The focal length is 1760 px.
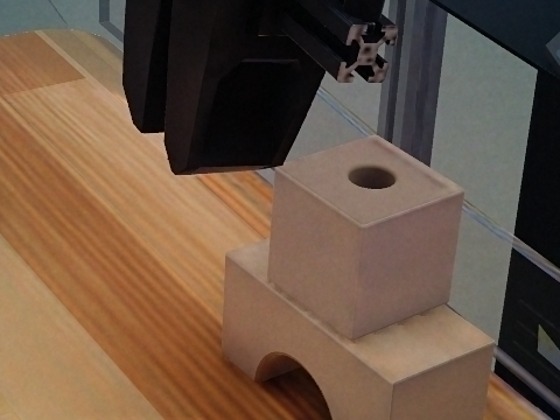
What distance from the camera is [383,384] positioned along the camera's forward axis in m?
0.366

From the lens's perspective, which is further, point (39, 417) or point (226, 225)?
point (226, 225)

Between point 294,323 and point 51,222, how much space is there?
10.4 centimetres

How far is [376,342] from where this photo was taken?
375mm

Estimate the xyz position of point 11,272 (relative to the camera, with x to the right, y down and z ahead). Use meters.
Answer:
(-0.068, 0.016, 0.444)

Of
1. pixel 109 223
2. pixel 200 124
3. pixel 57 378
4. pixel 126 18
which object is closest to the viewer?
pixel 200 124

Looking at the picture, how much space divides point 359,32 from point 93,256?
181 mm

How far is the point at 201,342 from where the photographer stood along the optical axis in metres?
0.422

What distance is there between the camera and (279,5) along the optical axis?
30.5cm

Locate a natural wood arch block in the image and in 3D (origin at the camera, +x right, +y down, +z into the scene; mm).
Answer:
(432, 376), at (32, 35, 370)

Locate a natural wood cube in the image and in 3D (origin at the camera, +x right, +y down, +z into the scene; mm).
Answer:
(377, 237), at (20, 6, 364)

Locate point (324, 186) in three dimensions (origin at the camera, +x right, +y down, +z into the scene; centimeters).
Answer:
(1.0, -0.5, 37.3)

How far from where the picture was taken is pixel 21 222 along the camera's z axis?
1.528 ft

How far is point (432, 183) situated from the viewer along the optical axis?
0.376m

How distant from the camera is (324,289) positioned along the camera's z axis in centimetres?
37.6

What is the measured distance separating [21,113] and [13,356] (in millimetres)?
125

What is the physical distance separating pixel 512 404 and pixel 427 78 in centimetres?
42.8

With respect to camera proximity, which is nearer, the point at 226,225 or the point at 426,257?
the point at 426,257

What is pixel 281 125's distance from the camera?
1.092 ft
